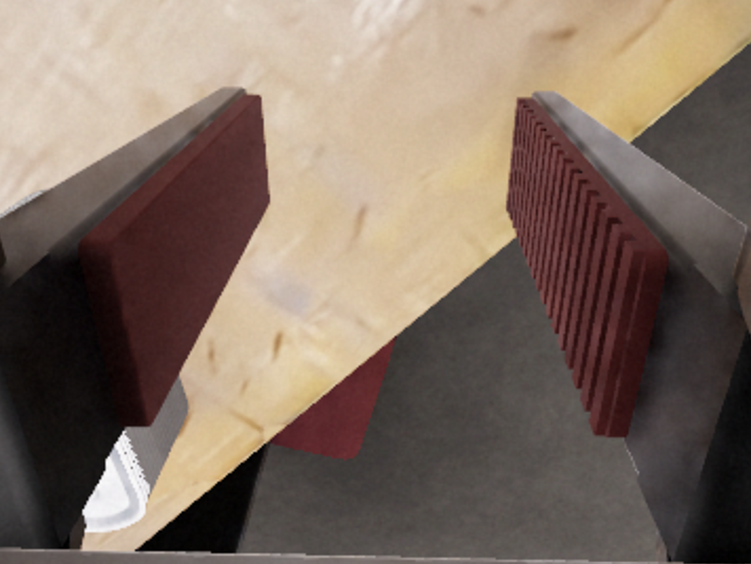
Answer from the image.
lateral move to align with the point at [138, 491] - left: 78 mm
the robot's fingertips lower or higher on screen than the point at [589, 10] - lower
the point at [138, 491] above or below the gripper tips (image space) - below
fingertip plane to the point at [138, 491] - 24 mm
